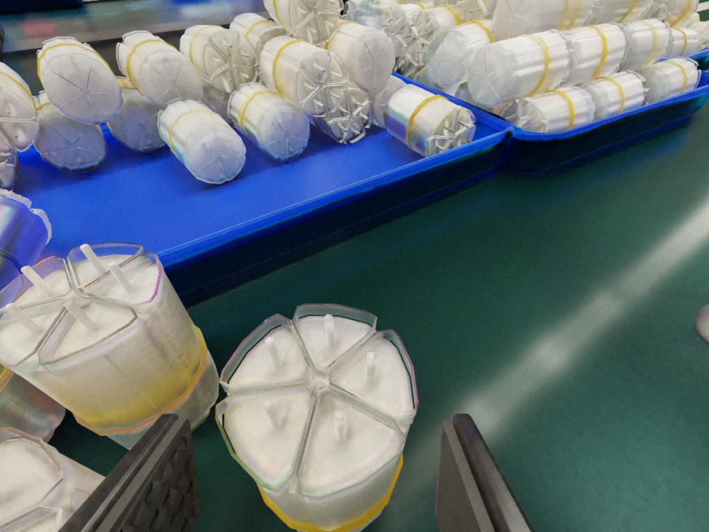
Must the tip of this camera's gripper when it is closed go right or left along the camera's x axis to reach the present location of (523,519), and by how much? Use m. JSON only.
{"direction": "right", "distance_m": 0.033}

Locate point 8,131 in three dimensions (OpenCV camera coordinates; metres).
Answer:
(-0.196, -0.076, 0.194)

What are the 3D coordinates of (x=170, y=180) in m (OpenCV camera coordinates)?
(-0.124, -0.058, 0.231)

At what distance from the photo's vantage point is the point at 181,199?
215mm

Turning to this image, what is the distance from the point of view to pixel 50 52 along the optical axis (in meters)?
0.201

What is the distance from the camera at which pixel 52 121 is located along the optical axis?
0.697 feet

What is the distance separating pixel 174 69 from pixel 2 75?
90mm

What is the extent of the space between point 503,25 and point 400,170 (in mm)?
163

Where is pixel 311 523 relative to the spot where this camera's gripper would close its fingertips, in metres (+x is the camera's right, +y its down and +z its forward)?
(-0.002, 0.015, 0.003)

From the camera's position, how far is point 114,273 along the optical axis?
3.34 inches

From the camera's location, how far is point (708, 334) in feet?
0.455

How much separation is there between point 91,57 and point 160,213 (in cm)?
9.9

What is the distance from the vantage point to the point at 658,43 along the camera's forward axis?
279 mm

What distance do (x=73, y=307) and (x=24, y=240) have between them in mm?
120

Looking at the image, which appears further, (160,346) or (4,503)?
(160,346)

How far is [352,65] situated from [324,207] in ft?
0.420

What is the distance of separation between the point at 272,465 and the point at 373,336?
0.031 m

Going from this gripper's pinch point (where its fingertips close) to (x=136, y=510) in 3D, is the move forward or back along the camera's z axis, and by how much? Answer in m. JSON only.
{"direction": "back", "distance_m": 0.021}

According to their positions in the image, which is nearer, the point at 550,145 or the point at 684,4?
the point at 550,145

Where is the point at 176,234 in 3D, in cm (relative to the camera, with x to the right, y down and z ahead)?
(-9.9, -1.7, 19.0)

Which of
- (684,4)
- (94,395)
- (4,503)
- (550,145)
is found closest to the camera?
(4,503)

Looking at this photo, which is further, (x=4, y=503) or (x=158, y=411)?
(x=158, y=411)

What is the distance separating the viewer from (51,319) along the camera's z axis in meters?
0.085

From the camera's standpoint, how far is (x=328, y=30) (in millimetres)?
243

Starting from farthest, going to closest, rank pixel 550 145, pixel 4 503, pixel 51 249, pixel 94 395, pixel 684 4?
pixel 684 4 → pixel 550 145 → pixel 51 249 → pixel 94 395 → pixel 4 503

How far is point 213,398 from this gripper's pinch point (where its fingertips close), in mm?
62

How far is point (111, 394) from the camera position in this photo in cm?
8.6
